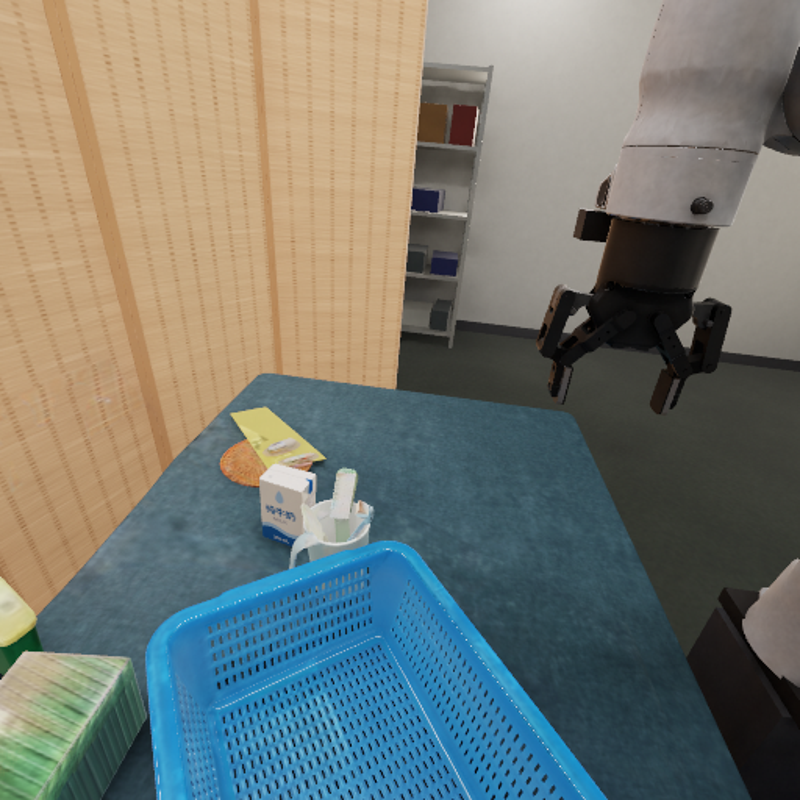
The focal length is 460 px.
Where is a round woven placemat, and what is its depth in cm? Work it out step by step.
Position in the image: (239, 467)
Edges: (228, 478), (259, 457)
Apparent size = sqrt((259 - 228)^2 + (478 - 457)^2) = 37 px
Real size: about 6.5 cm
Distance from the camera = focal length * real size / apparent size = 460 * 6.5 / 37 = 80.8 cm
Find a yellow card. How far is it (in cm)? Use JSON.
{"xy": [286, 442], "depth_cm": 83.7}
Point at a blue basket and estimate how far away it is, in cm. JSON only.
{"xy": [183, 692], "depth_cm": 39.1}
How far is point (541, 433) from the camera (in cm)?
100.0
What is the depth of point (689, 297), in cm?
36.9
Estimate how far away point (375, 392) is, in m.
1.106
